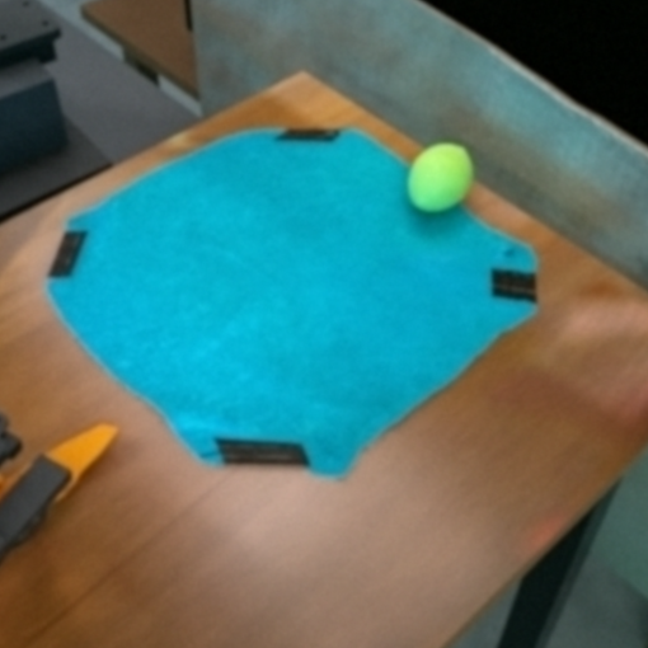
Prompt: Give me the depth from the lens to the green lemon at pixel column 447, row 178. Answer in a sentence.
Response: The camera sees the green lemon at pixel column 447, row 178 at a depth of 29.0in.

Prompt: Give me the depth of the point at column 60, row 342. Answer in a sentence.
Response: The camera sees the point at column 60, row 342 at a depth of 26.7in.

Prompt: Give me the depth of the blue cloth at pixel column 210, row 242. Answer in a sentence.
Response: The camera sees the blue cloth at pixel column 210, row 242 at a depth of 29.3in.

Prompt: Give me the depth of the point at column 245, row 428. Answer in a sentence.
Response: The camera sees the point at column 245, row 428 at a depth of 24.8in.

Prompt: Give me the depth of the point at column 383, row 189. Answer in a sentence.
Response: The camera sees the point at column 383, row 189 at a depth of 31.1in.

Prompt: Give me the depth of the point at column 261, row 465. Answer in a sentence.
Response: The camera sees the point at column 261, row 465 at a depth of 24.2in.

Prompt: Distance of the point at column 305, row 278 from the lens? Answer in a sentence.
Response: The estimated depth of the point at column 305, row 278 from the camera is 28.4in.

